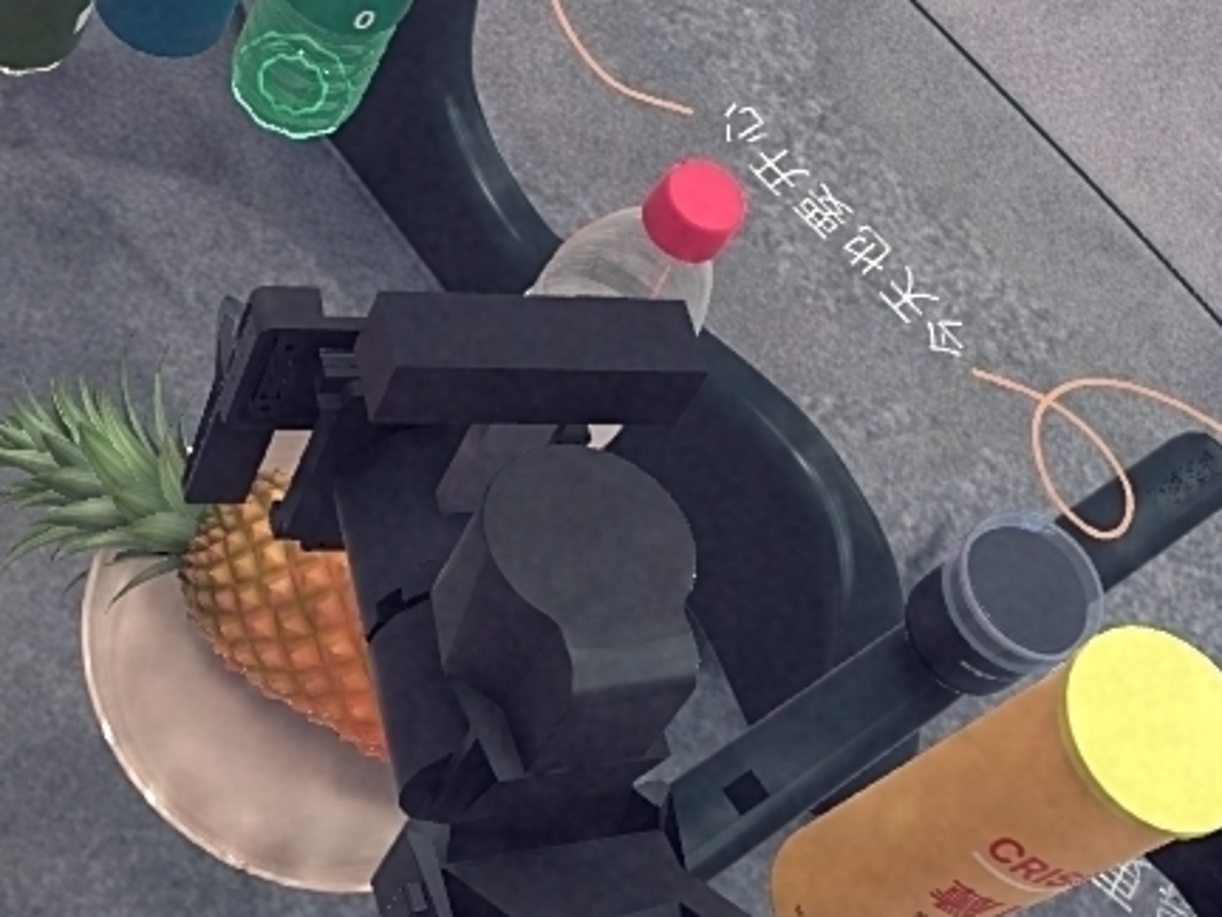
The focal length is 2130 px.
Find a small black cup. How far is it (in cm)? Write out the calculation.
Pixel: (1042, 607)
Opposite edges: (930, 673), (1077, 543)
Apparent size = sqrt((1077 - 930)^2 + (673 - 543)^2) = 196 px
Real size ≈ 8.5 cm
Depth = focal length * real size / apparent size = 2130 * 8.5 / 196 = 92.4 cm
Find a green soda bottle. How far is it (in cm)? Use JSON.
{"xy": [321, 1], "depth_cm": 88.7}
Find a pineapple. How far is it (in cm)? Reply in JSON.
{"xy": [125, 496], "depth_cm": 77.6}
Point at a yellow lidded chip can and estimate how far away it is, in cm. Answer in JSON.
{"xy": [977, 861], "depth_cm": 74.7}
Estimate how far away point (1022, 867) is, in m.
0.733
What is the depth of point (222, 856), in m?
0.767
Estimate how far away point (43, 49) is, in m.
0.925
